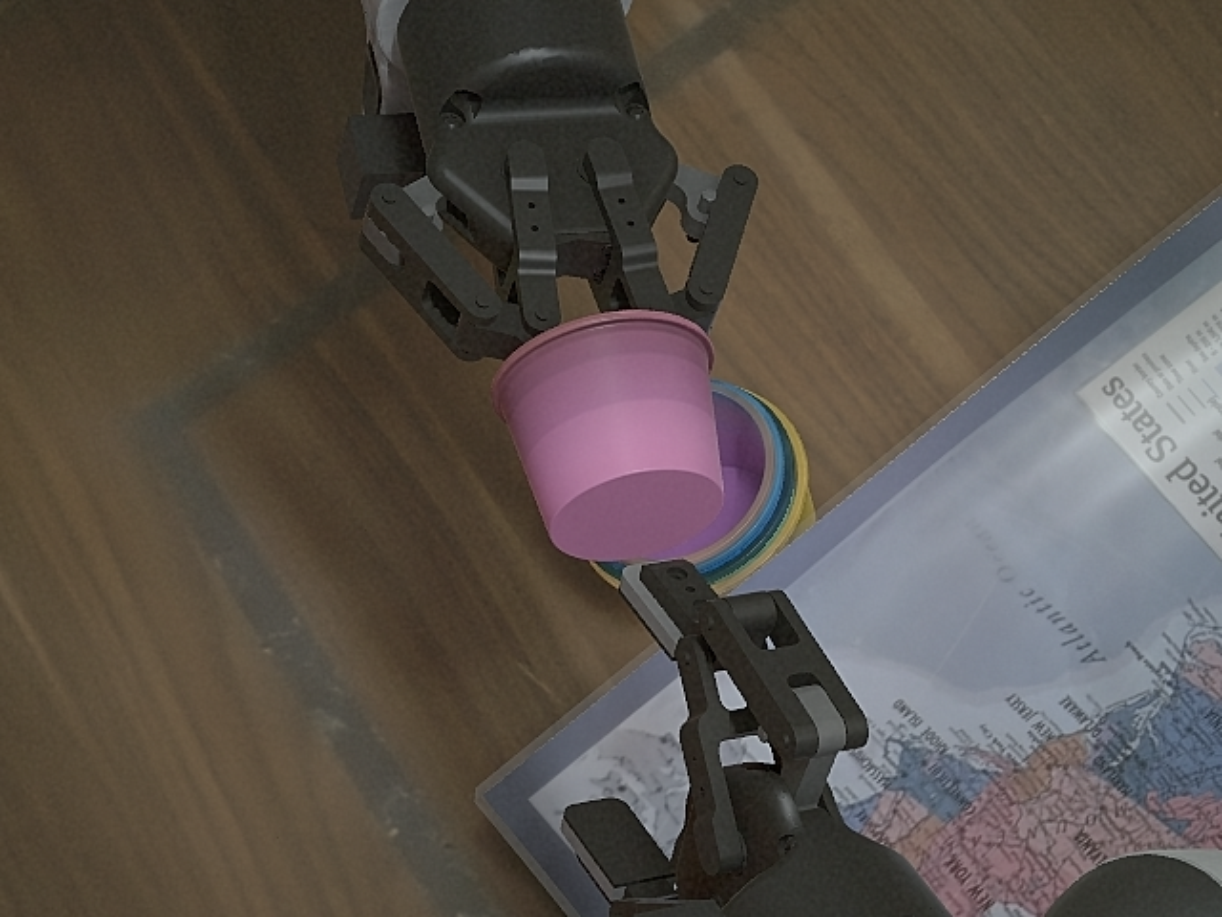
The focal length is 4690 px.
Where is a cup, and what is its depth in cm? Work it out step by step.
Position in the image: (606, 428)
Endpoints: (597, 313), (615, 561)
Apparent size = √((615 − 597)² + (561 − 313)²) = 249 px
True size ≈ 8.1 cm
Distance = focal length × true size / apparent size = 4690 × 8.1 / 249 = 152.6 cm
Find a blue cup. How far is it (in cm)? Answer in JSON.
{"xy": [749, 539], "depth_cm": 165.5}
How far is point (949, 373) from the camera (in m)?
1.725
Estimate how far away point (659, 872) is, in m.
1.418
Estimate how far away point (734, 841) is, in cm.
133.7
